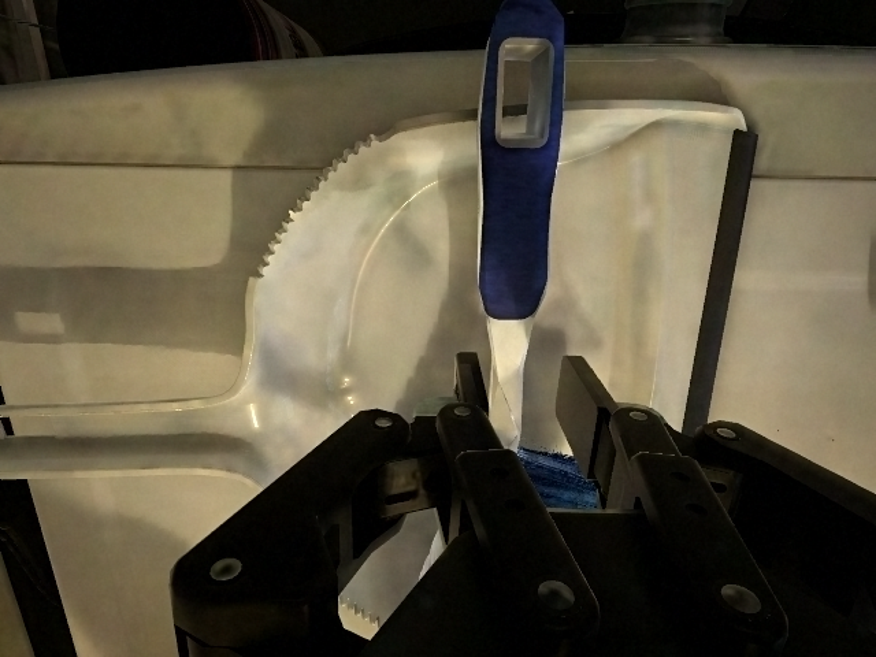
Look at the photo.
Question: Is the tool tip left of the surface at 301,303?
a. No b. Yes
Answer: a.

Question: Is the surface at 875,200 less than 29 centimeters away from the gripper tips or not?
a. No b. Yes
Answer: b.

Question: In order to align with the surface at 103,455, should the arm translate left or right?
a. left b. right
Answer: a.

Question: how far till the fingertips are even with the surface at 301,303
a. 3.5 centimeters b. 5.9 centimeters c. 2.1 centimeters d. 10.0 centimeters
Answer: b.

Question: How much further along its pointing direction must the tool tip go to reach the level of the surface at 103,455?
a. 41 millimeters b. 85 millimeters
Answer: a.

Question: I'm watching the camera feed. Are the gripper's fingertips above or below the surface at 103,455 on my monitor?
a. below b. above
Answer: b.

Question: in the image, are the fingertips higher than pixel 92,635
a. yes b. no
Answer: a.

